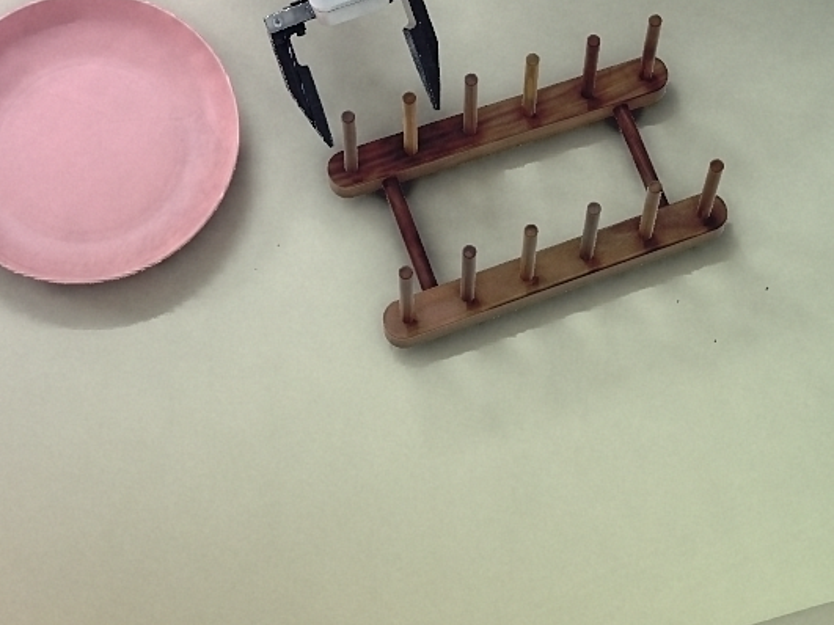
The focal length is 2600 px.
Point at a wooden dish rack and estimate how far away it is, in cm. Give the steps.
Location: (475, 291)
Edge pixels: (500, 100), (567, 290)
Apparent size = √((567 - 500)² + (290 - 100)²) = 201 px
Physical size ≈ 12.5 cm
Depth = focal length × physical size / apparent size = 2600 × 12.5 / 201 = 161.7 cm
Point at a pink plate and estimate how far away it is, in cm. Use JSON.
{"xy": [101, 134], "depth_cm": 159.8}
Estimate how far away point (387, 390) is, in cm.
153.5
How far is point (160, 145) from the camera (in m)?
1.593
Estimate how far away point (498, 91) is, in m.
1.604
